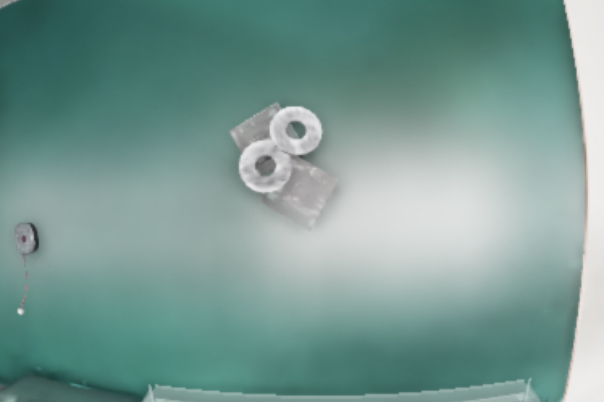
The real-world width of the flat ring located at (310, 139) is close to 3.3 centimetres.
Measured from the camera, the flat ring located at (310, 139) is 24.8 centimetres away.
